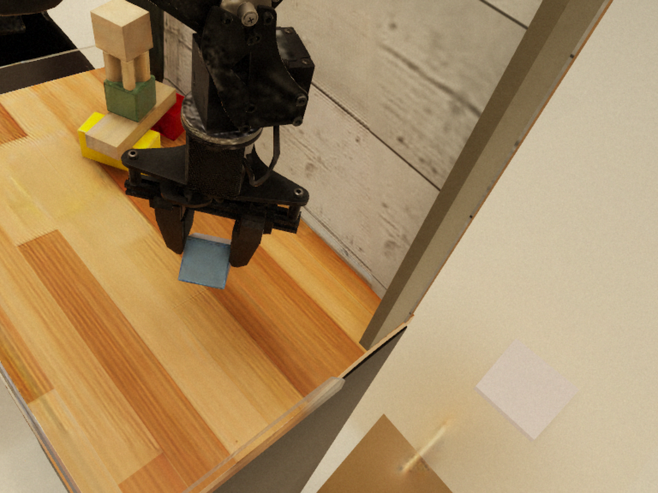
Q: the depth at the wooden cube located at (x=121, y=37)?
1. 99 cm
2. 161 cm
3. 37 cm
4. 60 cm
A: 3.
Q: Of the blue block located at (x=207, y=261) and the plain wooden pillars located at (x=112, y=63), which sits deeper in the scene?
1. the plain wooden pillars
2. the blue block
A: 1.
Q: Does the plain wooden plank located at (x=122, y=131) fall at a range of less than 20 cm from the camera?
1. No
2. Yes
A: 1.
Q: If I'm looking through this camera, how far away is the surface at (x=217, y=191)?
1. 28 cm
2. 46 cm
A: 1.
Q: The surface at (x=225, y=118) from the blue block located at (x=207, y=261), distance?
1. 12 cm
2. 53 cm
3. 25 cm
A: 1.
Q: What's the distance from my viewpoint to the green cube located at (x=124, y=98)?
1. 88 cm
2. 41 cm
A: 2.
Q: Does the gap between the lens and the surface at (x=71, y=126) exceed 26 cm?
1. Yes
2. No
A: 1.
